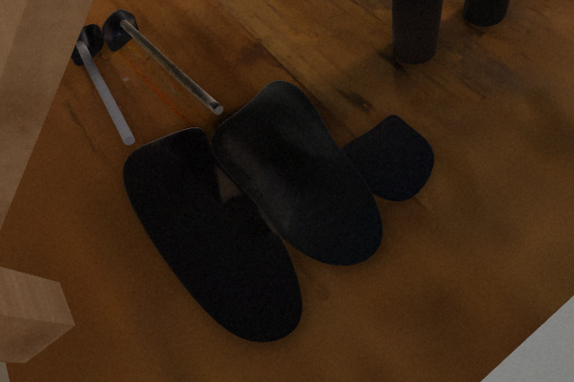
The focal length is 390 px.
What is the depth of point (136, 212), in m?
0.317
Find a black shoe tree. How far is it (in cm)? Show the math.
Position in the image: (188, 200)
Edge pixels: (172, 271), (259, 207)
Size in pixels = √((259 - 172)² + (271 - 207)²) = 108 px
Physical size ≈ 7.8 cm
Depth = focal length · physical size / size in pixels = 390 · 7.8 / 108 = 28.2 cm
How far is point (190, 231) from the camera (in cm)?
28.9
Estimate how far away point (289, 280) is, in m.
0.264
